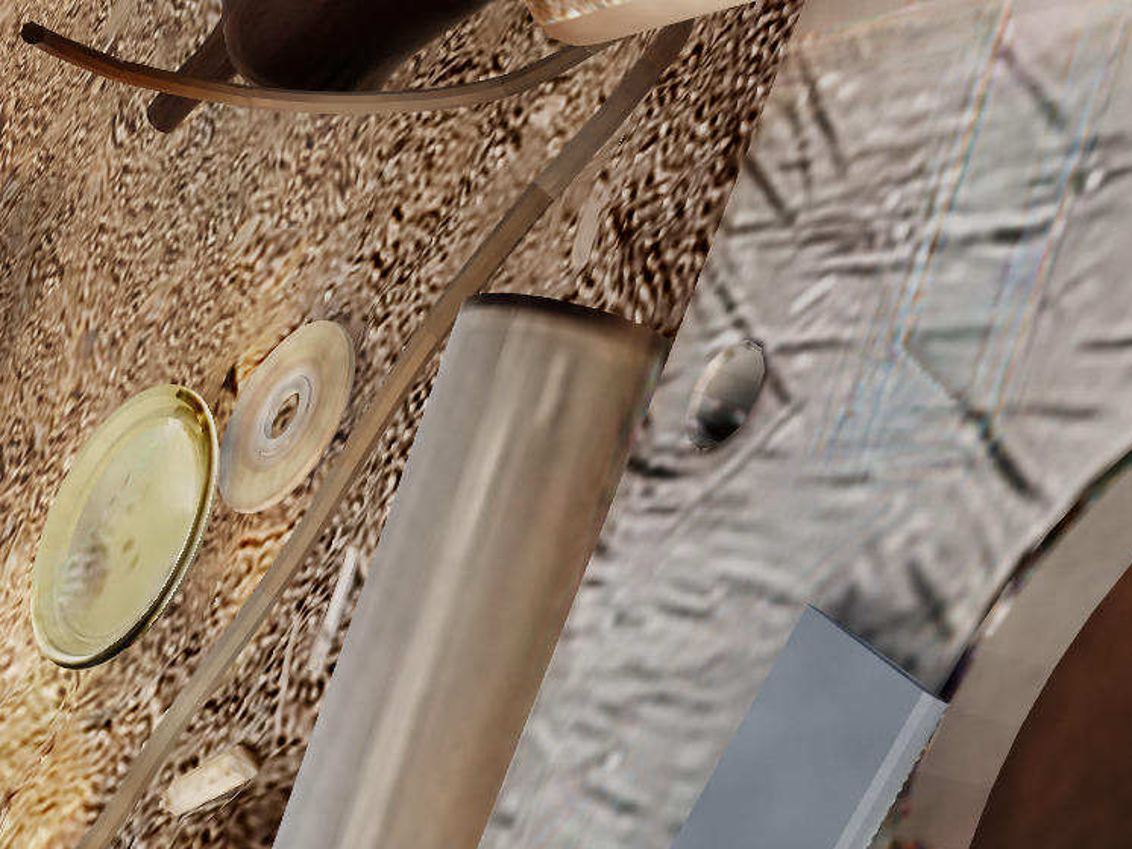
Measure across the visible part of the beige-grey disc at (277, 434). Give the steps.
Physical span ≈ 5.9 cm
Edge pixels: (239, 511), (334, 322)
Span in pixels = sqrt((334 - 239)^2 + (511 - 322)^2) = 212 px
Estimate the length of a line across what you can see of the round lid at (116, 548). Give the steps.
Physical span ≈ 8.8 cm
Edge pixels: (62, 668), (188, 389)
Span in pixels = sqrt((188 - 62)^2 + (668 - 389)^2) = 306 px
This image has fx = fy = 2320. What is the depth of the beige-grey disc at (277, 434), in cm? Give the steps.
Depth = focal length * physical span / span in pixels = 2320 * 5.9 / 212 = 64.6 cm
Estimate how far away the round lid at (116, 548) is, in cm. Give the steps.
Depth = focal length * physical span / span in pixels = 2320 * 8.8 / 306 = 66.7 cm
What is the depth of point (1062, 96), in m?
0.284
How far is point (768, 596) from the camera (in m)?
0.290
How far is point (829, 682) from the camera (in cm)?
26.6
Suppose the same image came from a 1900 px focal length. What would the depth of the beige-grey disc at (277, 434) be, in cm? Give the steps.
Depth = focal length * physical span / span in pixels = 1900 * 5.9 / 212 = 52.9 cm
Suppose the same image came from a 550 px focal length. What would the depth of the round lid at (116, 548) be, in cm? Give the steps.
Depth = focal length * physical span / span in pixels = 550 * 8.8 / 306 = 15.8 cm
